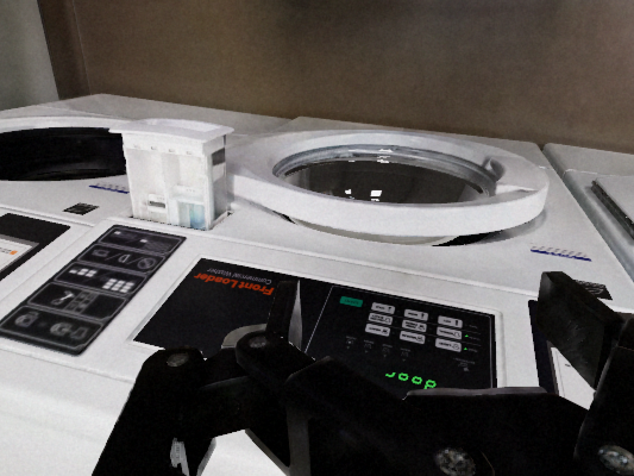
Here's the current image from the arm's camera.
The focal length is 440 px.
Prompt: Depth to the open washing machine drawer @ [190, 166], please.
Response: 0.624 m

Prompt: How much distance separates the camera from the spot at pixel [425, 70]?
Response: 1.227 m

Prompt: Is the spot at pixel [288, 85] less than 2.9 m out from the lens?
Response: Yes

